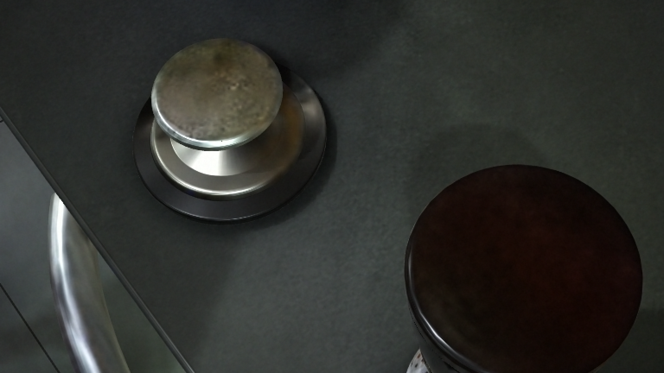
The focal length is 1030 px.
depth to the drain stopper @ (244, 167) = 0.417 m.
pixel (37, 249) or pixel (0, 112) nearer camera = Pixel (0, 112).
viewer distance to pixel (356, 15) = 0.467 m.
